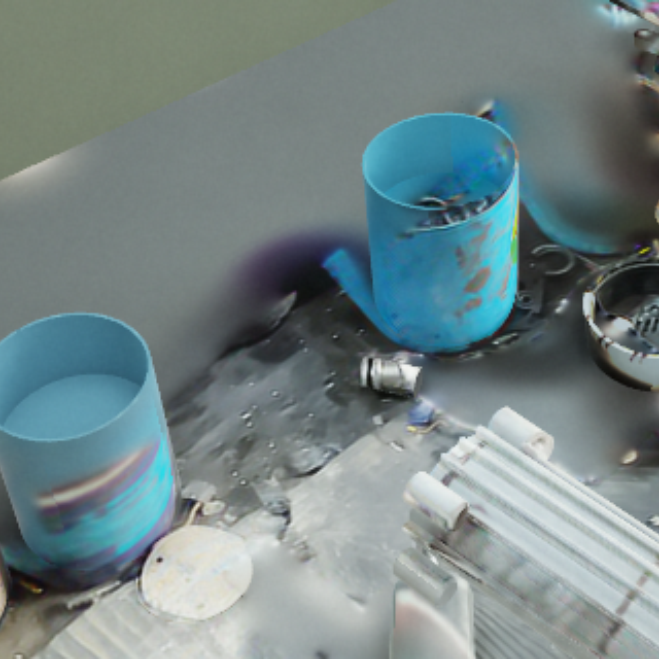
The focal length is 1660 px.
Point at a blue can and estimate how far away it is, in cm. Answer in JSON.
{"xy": [435, 198], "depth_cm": 114.9}
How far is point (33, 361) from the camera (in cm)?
102.7
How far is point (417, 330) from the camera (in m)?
1.139
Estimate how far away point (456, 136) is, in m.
1.145
